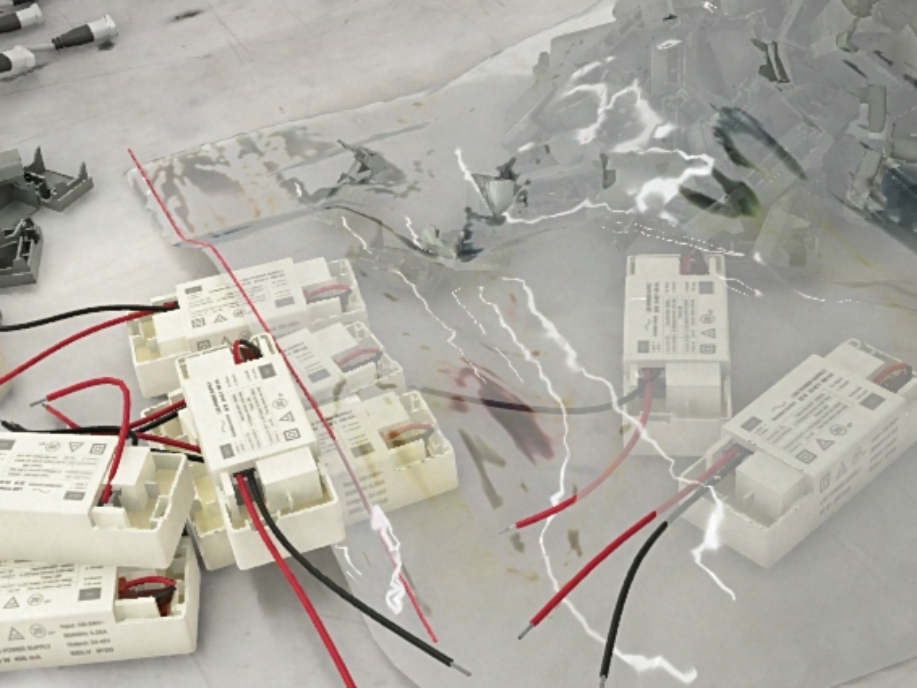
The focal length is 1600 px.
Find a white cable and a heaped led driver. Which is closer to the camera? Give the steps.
White cable: pixel (28, 16), depth ≈ 100.1 cm
Heaped led driver: pixel (12, 628), depth ≈ 57.2 cm
Comparison: 57.2 < 100.1
Answer: heaped led driver
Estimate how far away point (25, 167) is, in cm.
84.9
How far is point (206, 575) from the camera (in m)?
0.61
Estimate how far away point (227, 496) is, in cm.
56.3
